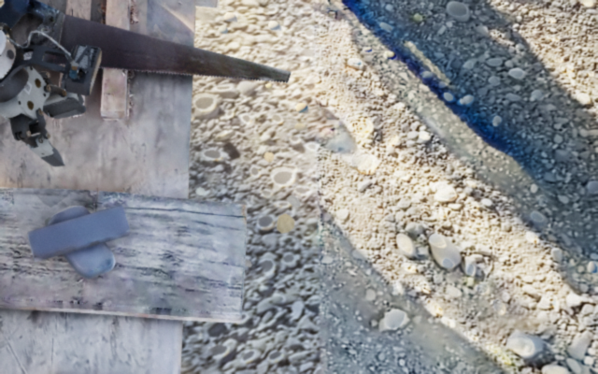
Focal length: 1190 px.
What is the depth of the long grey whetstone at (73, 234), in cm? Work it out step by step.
True span ≈ 14.8 cm
Opposite edges: (31, 247), (126, 219)
Span in pixels = √((126 − 31)² + (247 − 219)²) = 99 px
Distance = focal length × true span ÷ span in pixels = 1190 × 14.8 ÷ 99 = 177.9 cm
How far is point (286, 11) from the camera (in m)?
3.12
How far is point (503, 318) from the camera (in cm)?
272.9
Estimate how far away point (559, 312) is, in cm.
274.9
